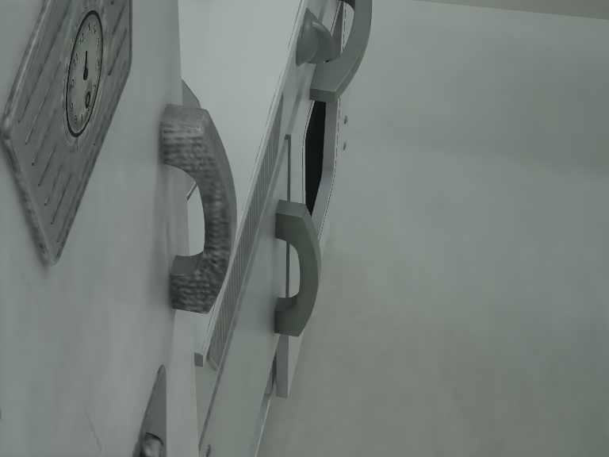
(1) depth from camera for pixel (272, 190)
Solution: 1.14 m
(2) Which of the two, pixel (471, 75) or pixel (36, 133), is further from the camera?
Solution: pixel (471, 75)
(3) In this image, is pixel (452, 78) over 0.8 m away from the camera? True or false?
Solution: true
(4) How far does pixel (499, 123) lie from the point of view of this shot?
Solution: 1.70 m
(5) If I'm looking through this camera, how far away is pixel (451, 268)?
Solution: 1.59 m
